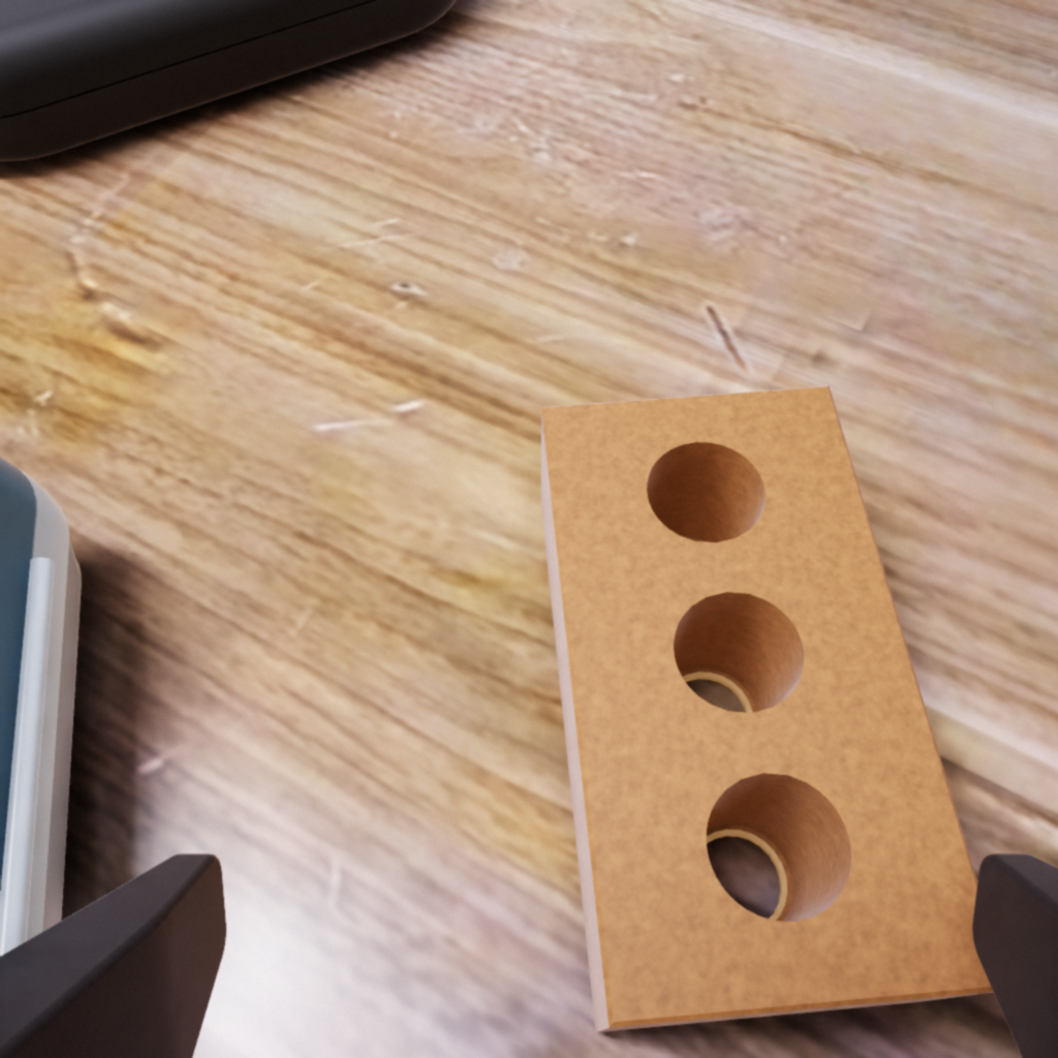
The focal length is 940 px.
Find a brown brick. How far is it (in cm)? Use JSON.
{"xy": [781, 545], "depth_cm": 15.2}
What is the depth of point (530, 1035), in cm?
14.9
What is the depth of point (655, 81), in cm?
26.3
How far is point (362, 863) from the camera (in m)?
0.162
